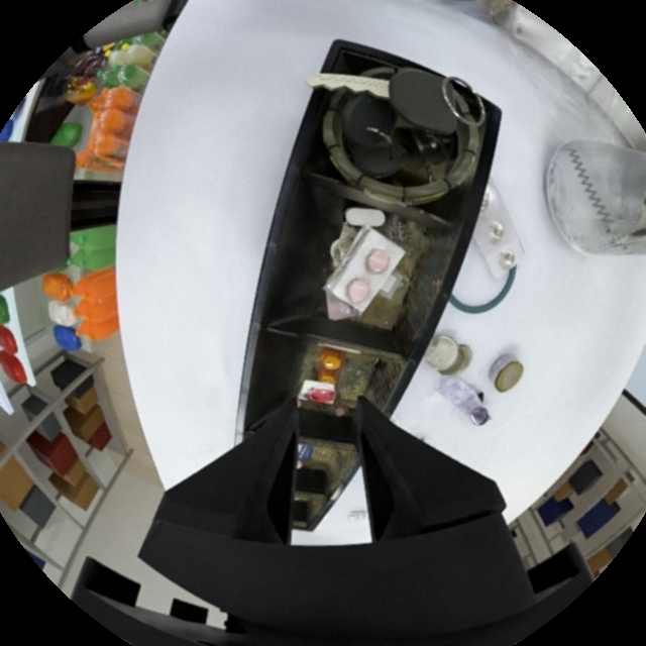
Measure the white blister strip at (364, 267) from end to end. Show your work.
True span ≈ 3.9 cm
Opposite edges: (343, 300), (385, 237)
Span in the image = √((385 − 343)² + (300 − 237)²) = 76 px
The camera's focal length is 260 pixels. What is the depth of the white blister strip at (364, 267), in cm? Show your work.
Depth = focal length × true span / span in the image = 260 × 3.9 / 76 = 13.3 cm
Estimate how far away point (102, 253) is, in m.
0.855
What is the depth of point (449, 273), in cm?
10.2
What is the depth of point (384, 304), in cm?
14.0
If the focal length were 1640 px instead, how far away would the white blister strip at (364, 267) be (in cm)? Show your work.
Depth = focal length × true span / span in the image = 1640 × 3.9 / 76 = 84.2 cm
